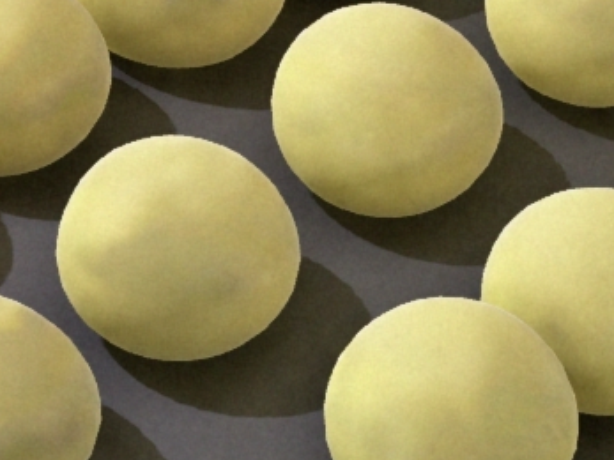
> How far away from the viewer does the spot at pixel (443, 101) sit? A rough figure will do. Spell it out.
thirty-eight centimetres
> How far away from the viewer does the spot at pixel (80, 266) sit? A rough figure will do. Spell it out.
thirty-six centimetres
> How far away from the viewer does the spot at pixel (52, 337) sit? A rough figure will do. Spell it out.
thirty-five centimetres
